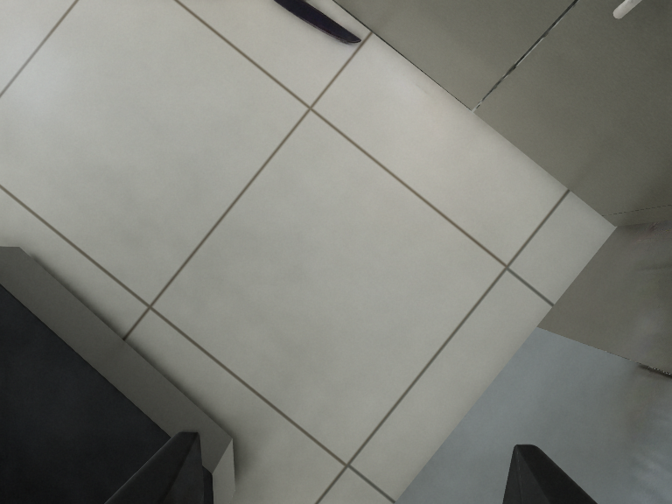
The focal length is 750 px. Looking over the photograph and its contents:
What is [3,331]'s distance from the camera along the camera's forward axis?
1.048m

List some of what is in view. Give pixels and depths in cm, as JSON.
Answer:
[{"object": "black strip", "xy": [308, 15], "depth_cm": 128.4}]

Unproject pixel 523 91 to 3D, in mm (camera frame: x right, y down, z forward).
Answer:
(241, -206, 960)

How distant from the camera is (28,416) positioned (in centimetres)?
104.7

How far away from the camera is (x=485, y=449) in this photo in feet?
3.290

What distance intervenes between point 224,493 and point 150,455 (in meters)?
0.157

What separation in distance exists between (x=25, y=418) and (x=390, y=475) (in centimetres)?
60.2

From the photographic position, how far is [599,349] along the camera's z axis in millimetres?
902

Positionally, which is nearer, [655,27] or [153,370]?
[655,27]

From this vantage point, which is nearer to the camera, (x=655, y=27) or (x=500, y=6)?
(x=655, y=27)

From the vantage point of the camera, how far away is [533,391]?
3.273 feet

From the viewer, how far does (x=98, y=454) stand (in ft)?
3.434

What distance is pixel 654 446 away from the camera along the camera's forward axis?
2.124ft

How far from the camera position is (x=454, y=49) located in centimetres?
100.6

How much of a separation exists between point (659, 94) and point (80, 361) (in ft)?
2.643

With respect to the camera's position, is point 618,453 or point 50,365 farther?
point 50,365

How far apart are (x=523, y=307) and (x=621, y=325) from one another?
397mm

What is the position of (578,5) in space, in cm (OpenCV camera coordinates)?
(22.2, -22.5, 68.3)
